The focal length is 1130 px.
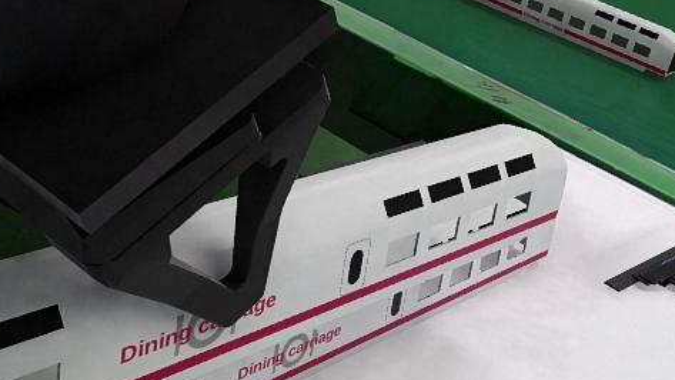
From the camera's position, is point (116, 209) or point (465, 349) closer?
point (116, 209)

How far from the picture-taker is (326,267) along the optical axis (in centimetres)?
33.4

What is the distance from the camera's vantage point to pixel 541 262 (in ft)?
1.812

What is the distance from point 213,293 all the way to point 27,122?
0.266 ft

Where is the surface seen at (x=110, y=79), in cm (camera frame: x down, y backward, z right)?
(-2.2, -22.5, -4.4)

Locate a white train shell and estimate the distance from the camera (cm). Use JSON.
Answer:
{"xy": [47, 302], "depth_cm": 26.8}

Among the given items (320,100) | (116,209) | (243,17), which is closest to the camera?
(116,209)

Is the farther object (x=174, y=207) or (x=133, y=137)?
(x=174, y=207)

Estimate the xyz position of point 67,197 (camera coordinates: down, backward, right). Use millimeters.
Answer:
(1, -207, -48)

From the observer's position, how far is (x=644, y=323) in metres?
0.519

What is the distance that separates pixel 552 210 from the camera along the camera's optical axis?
0.430 m

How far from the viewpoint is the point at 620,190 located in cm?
65.0

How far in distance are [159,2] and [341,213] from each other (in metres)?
0.125

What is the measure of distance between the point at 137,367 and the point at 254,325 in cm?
4.0

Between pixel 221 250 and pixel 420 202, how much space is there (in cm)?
8.2

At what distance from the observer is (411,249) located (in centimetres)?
46.1

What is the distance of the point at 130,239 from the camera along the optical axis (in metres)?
0.233

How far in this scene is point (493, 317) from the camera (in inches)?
19.57
